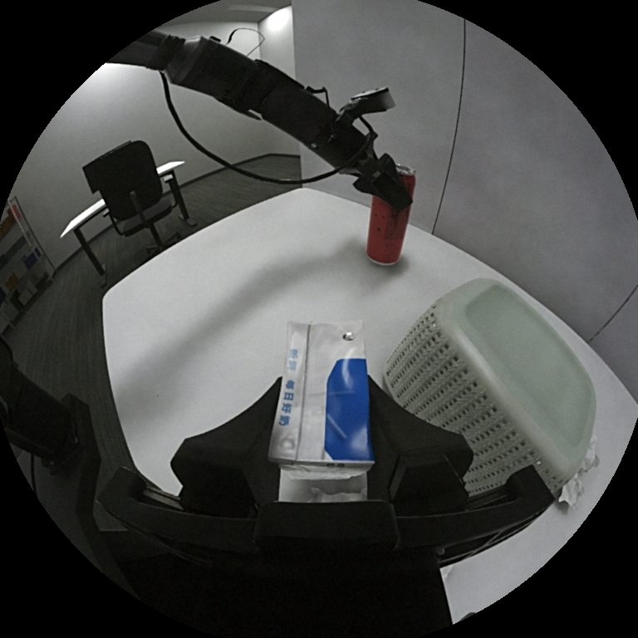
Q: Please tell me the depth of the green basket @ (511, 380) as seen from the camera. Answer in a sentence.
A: The distance from the camera to the green basket @ (511, 380) is 0.102 metres.
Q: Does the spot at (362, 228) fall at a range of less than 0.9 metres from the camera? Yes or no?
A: Yes.
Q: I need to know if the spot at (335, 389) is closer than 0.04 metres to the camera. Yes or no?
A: No.
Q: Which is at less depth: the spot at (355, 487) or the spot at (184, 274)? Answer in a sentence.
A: In this photo, of the spot at (355, 487) and the spot at (184, 274), the one closer to the camera is the spot at (355, 487).
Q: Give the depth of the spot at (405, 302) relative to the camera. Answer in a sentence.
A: The distance between the lens and the spot at (405, 302) is 0.289 metres.
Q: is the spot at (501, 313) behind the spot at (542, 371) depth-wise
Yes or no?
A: Yes.
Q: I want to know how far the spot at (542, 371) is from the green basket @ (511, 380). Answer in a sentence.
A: Measured in 3D, the distance from the spot at (542, 371) to the green basket @ (511, 380) is 0.043 metres.
